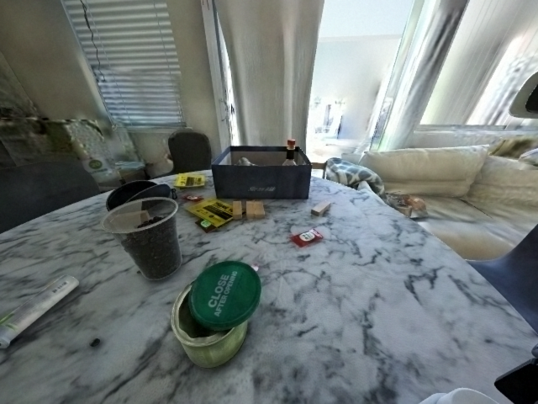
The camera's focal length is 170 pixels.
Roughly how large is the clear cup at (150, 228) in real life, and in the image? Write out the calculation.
Real size ≈ 14.1 cm
Opposite edges: (127, 202), (181, 263)
Apparent size = √((181 - 127)² + (263 - 202)²) = 81 px
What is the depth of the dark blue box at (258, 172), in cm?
51.9
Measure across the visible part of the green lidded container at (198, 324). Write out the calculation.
Real size ≈ 9.6 cm
Opposite edges: (173, 304), (236, 354)
Apparent size = √((236 - 173)² + (354 - 304)²) = 80 px
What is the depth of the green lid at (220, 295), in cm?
20.1
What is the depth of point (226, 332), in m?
0.17
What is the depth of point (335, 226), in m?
0.43
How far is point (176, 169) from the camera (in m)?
1.70
